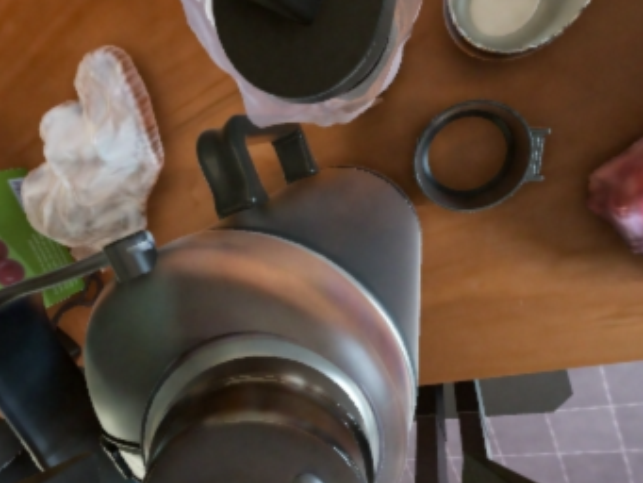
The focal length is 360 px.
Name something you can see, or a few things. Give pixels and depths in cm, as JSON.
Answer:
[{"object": "dark grey plastic ring", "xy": [510, 174], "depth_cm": 27.4}]

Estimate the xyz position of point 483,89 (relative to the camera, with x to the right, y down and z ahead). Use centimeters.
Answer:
(11.5, -10.9, 27.1)

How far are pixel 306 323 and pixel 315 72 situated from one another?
0.101 m

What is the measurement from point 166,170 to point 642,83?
1.254 feet

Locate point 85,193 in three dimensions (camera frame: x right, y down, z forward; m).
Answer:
(-0.197, -0.040, 0.282)

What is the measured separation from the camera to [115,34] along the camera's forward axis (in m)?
0.327

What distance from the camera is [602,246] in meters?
0.285

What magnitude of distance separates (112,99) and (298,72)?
22.2cm

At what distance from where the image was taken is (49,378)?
15.3 cm

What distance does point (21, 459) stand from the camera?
197 mm

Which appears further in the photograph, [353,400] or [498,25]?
[498,25]

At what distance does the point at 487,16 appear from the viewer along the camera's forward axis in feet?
0.823

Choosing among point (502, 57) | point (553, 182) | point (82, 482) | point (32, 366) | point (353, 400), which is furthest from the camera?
point (553, 182)

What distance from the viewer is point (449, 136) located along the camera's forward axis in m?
0.286

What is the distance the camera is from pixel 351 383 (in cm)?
10.1

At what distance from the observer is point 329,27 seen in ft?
0.454

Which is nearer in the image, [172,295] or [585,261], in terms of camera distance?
[172,295]

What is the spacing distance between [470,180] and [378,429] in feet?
0.774
